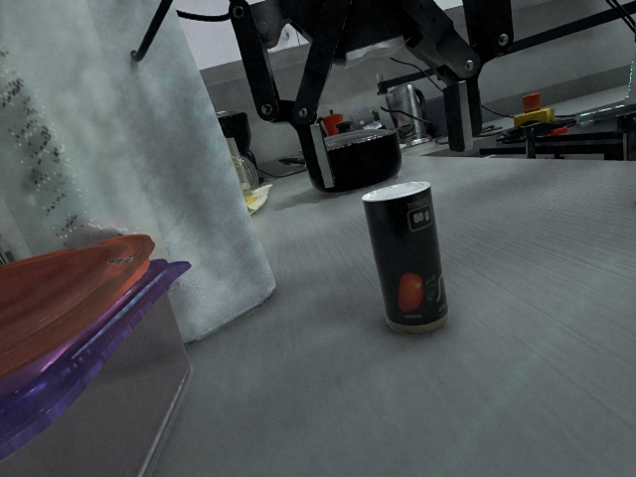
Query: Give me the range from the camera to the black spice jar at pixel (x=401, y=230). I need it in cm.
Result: 18.1 centimeters.
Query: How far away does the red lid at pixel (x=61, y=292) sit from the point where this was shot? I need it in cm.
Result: 14.1 centimeters.
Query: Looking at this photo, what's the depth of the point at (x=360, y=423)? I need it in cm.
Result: 15.3 centimeters.
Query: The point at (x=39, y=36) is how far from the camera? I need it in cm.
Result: 19.5 centimeters.
